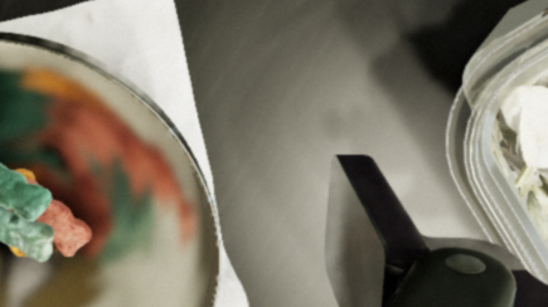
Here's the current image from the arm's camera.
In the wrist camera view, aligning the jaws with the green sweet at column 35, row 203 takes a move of 3.3 centimeters left and 4.3 centimeters down.
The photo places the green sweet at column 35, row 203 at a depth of 25.4 centimeters.
